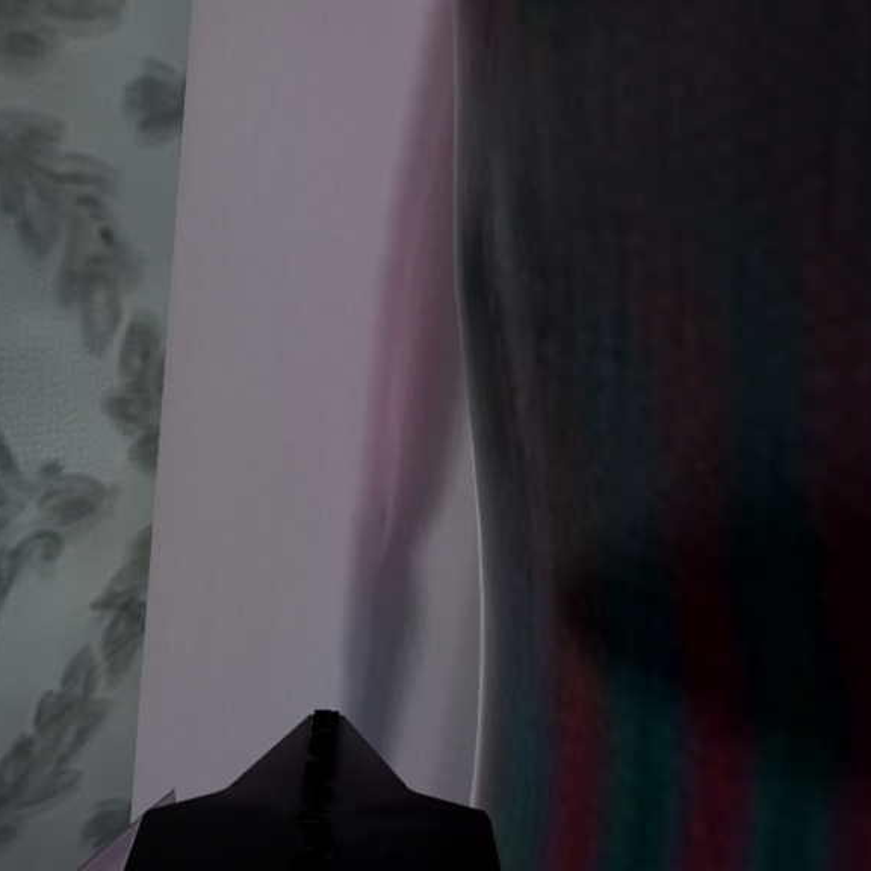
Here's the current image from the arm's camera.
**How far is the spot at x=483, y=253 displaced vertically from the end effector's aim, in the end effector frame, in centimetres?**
up 4.9 cm

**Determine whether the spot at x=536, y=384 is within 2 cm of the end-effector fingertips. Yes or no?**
no

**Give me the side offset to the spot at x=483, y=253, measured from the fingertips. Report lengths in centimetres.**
right 1.7 cm

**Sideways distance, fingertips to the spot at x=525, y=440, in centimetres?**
right 2.2 cm

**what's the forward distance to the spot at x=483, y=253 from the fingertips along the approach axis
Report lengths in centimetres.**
1.9 cm

